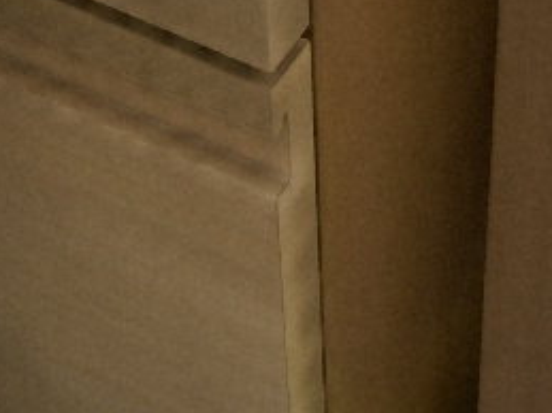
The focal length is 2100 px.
Q1. What's the depth of the spot at (156, 182) in this frame? Answer in centimeters.
A1. 55.8 cm

Q2. For the log: distance between the spot at (163, 311) and the spot at (299, 141)? Answer in centimeters.
A2. 9.9 cm

Q3. I need the actual distance from the spot at (346, 96) to the spot at (156, 182), not the on-screen one. Answer in centimeters.
A3. 5.5 cm

Q4. Tell me the distance between the spot at (512, 252) and the spot at (79, 367). Answer in centimeters.
A4. 14.1 cm

